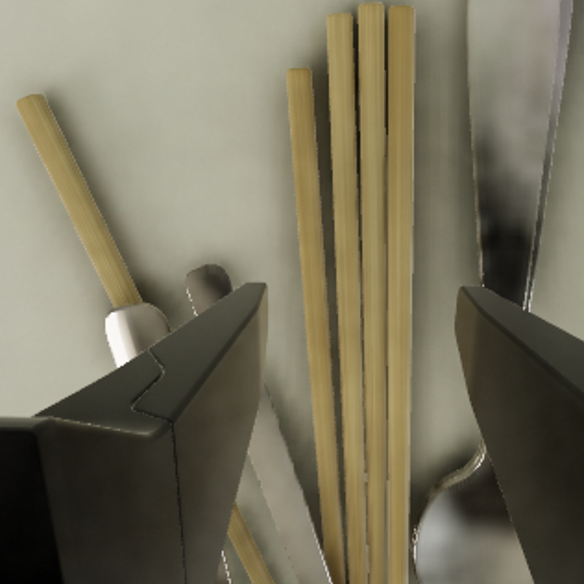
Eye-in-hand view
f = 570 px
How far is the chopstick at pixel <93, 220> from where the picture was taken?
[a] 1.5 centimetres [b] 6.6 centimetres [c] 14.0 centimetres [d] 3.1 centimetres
c
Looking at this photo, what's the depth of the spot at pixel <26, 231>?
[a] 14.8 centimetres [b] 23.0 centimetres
a
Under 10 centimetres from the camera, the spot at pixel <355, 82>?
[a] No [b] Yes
a
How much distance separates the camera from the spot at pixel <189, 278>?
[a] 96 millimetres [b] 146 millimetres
b
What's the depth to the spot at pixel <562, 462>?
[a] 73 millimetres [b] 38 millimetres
a
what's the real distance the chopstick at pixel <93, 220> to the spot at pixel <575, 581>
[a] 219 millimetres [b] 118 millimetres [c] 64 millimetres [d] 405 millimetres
b
